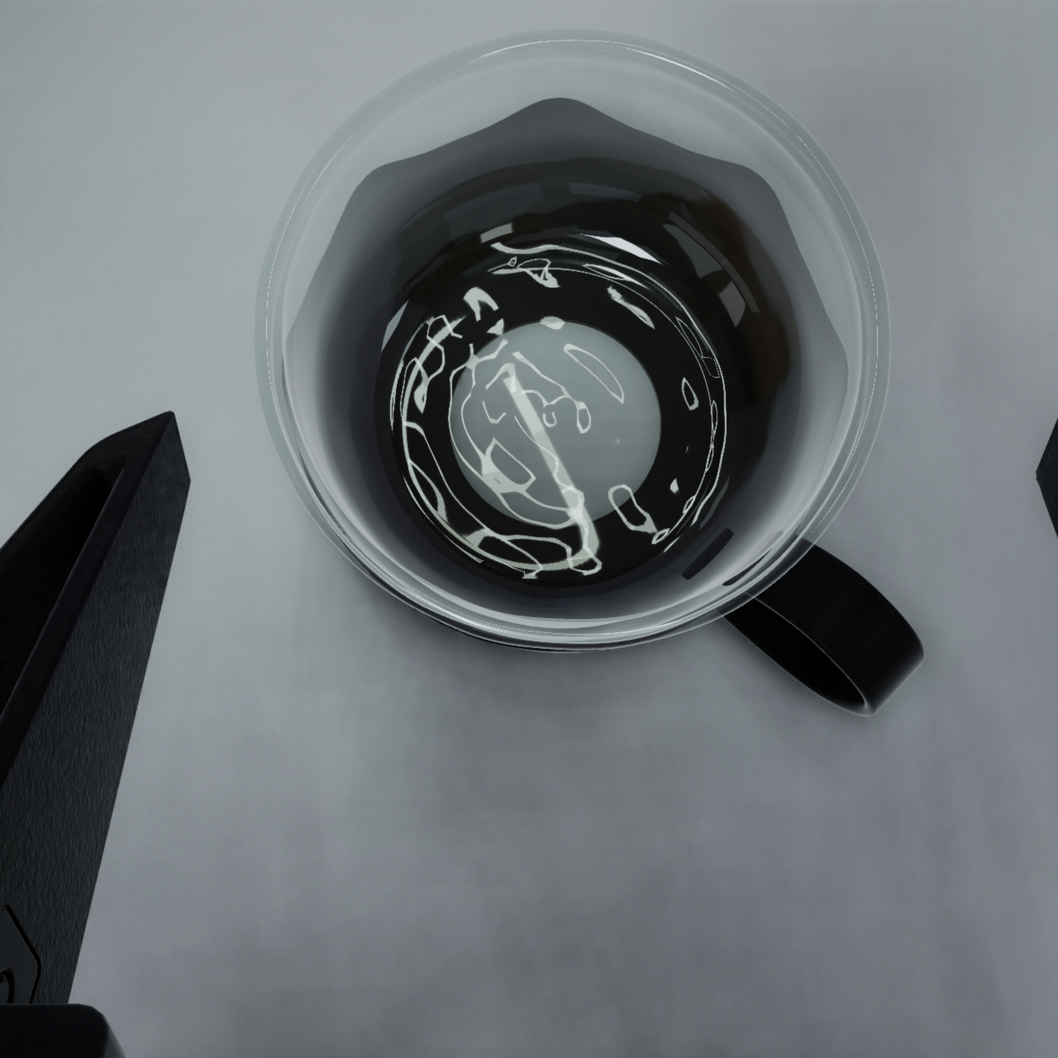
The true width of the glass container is 74 millimetres.
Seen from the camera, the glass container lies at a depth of 183 millimetres.
